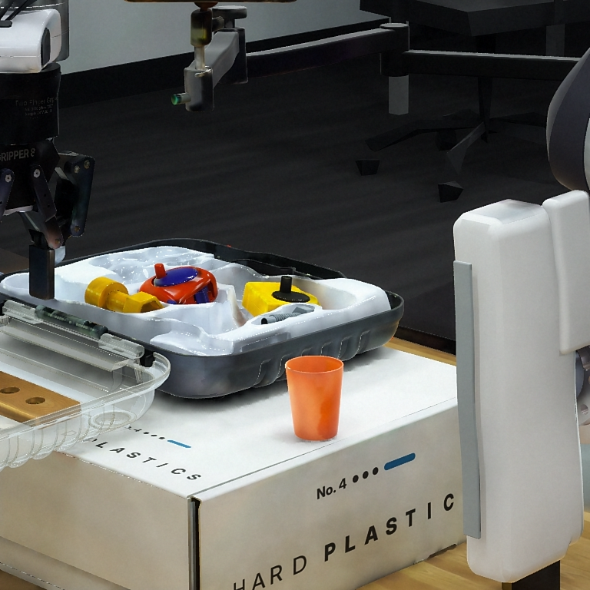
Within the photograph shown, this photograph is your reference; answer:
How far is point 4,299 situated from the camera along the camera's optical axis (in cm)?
177.7

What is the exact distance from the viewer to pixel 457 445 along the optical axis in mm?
1669

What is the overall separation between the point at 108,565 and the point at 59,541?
5.2 cm

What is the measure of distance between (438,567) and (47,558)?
283 millimetres

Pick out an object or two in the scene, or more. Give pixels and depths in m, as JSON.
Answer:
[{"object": "orange cup", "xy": [313, 405], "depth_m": 1.576}]

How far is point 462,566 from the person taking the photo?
1.656 metres

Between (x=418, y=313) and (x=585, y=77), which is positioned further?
(x=418, y=313)

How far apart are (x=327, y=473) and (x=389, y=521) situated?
0.273ft

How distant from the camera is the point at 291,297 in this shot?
5.787 ft

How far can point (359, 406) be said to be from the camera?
65.30 inches

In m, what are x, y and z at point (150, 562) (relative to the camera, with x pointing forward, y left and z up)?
(1.530, 0.097, -0.180)

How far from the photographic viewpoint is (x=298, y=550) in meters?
1.563

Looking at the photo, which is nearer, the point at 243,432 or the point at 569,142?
the point at 569,142

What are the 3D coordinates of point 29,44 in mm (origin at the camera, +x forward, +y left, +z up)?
(1501, 175, 165)

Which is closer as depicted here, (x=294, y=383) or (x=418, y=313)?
(x=294, y=383)

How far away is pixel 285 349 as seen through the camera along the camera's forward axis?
167.4 centimetres

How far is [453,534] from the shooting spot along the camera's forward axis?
66.38 inches

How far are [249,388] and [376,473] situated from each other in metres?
0.146
